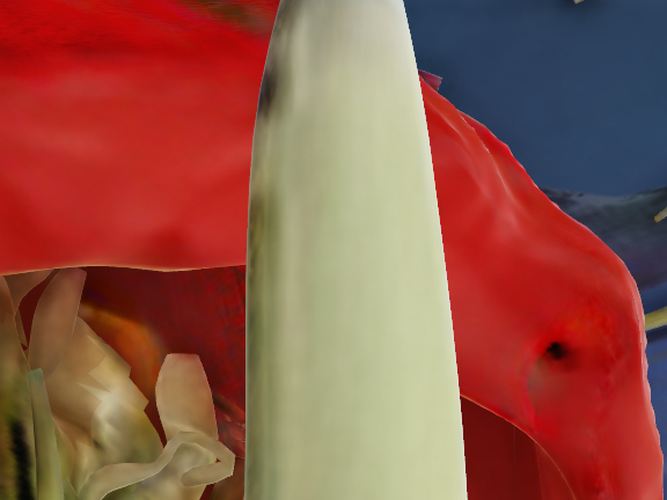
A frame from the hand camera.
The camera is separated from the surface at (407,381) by 10.0 centimeters.
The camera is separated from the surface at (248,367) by 10.5 centimeters.
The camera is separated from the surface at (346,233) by 10.1 centimeters.
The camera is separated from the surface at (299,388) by 10.0 centimeters.
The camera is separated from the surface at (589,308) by 20.4 centimeters.
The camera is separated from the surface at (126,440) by 26.5 centimeters.
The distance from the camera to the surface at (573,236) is 21.0 centimeters.
